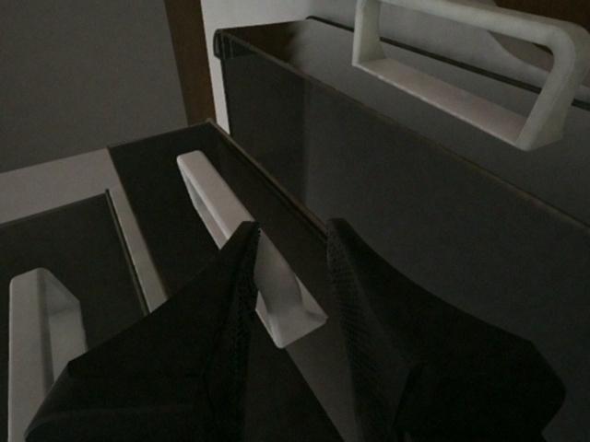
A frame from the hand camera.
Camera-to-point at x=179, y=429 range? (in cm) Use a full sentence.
The camera sees the point at x=179, y=429 at a depth of 4.1 centimeters.
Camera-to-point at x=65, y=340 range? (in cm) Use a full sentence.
The camera sees the point at x=65, y=340 at a depth of 15.7 centimeters.
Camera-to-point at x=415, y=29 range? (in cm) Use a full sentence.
The camera sees the point at x=415, y=29 at a depth of 19.5 centimeters.
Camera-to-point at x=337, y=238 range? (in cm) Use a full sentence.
The camera sees the point at x=337, y=238 at a depth of 9.5 centimeters.
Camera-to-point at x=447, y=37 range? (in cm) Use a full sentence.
The camera sees the point at x=447, y=37 at a depth of 18.1 centimeters.
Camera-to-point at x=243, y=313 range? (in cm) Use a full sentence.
The camera sees the point at x=243, y=313 at a depth of 8.5 centimeters.
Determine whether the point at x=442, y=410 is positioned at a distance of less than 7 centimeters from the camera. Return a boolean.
True
